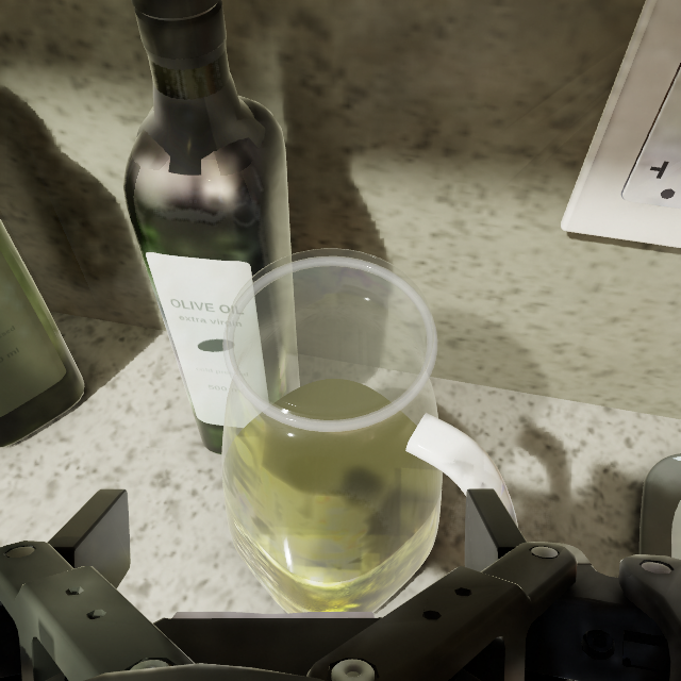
What's the distance from my viewpoint to the clear jug at (350, 538)? Roughly is fine. -> 0.26 m
For the log: distance between point (46, 601) and the clear jug at (350, 538)? Roughly is fine. -> 0.17 m
How far off is point (500, 151) from whoever took this picture? Roughly is fine. -> 0.29 m
Between point (46, 601) and point (462, 329), which is nearer the lens? -> point (46, 601)
Tell me how far into the scene point (267, 627) sits, measured from the camera. Roughly is fine. -> 0.11 m
Next: point (5, 574) or point (39, 412), which is closer to the camera? -> point (5, 574)
